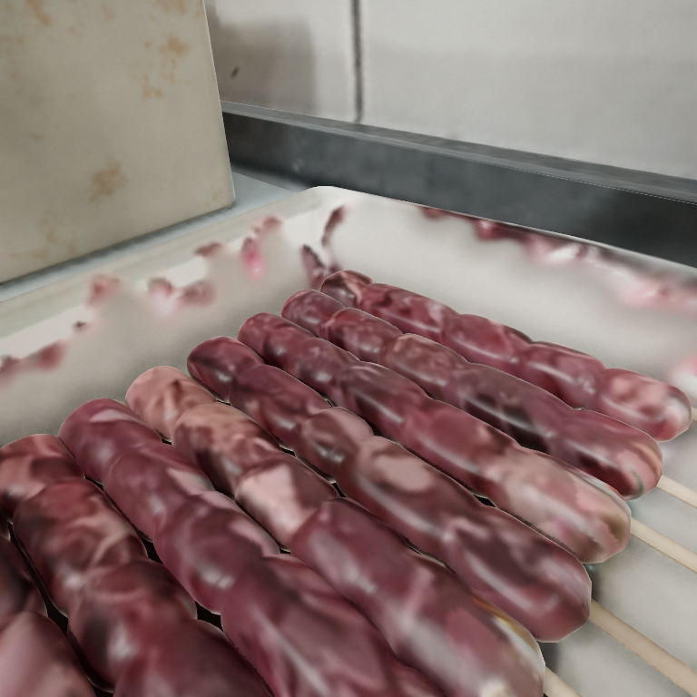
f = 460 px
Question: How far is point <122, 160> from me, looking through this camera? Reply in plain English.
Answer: The distance between the lens and point <122, 160> is 11.0 inches.

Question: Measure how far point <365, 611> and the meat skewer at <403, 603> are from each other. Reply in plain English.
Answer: A straight line from point <365, 611> to the meat skewer at <403, 603> would be 0.4 inches long.

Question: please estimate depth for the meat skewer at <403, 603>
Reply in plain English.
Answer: From where the picture was taken, the meat skewer at <403, 603> is about 3.8 inches away.

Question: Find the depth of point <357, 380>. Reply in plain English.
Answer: The z-distance from the camera to point <357, 380> is 6.0 inches.

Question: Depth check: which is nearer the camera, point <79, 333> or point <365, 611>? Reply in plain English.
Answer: Of the two, point <79, 333> and point <365, 611>, the one nearest the camera is point <365, 611>.

